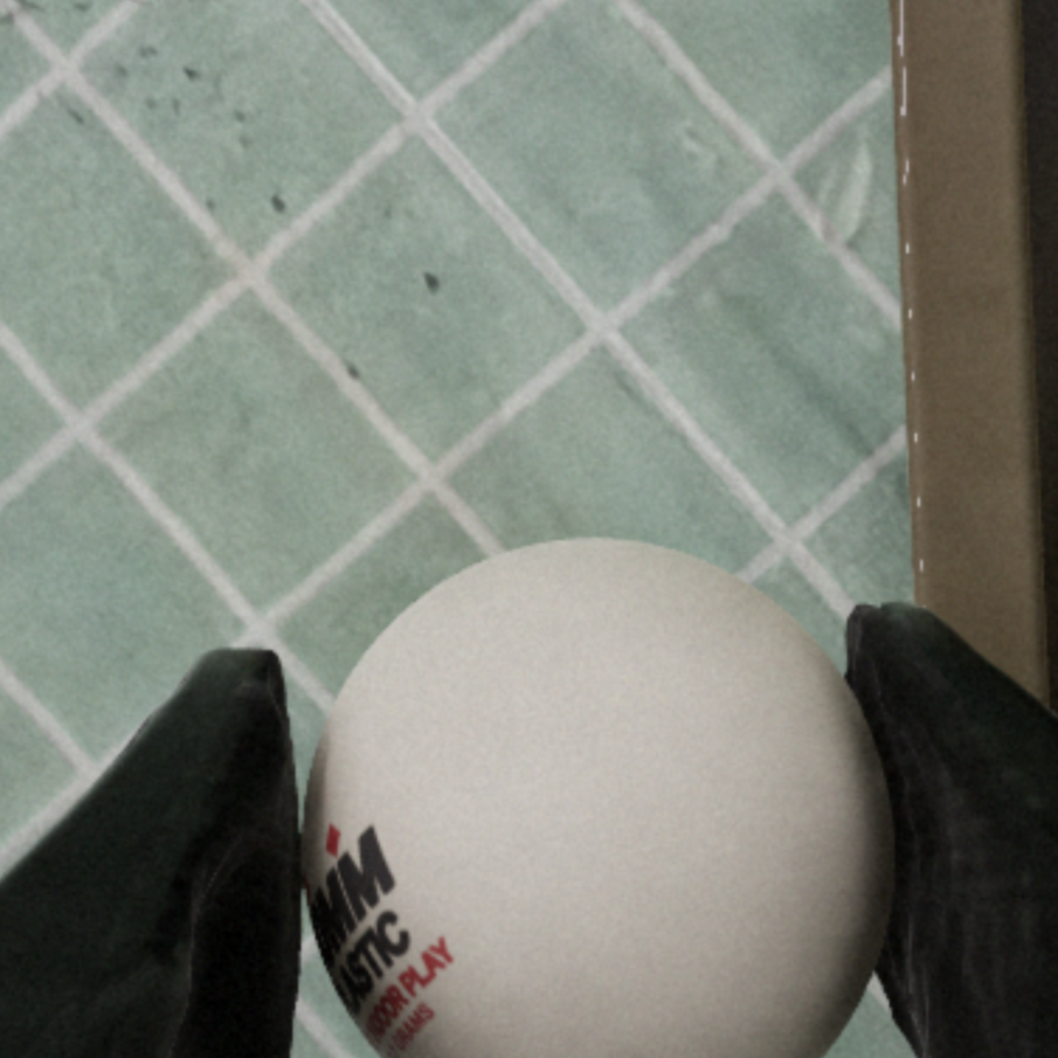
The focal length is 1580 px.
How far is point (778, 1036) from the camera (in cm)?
9.3
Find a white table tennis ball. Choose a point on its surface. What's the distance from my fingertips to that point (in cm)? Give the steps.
Where the fingertips would meet: pixel (586, 731), depth ≈ 11.9 cm
White table tennis ball: pixel (665, 797), depth ≈ 9.1 cm
Ahead = object depth - fingertip depth = 9.1 - 11.9 = -2.8 cm
Right of the fingertips ≈ 0.3 cm
Down from the fingertips ≈ -0.3 cm
Total distance = √(ahead² + right² + down²) = √((-2.8)² + 0.3² + (-0.3)²) = 2.8 cm
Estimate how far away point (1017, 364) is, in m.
0.182
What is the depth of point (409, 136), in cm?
26.9
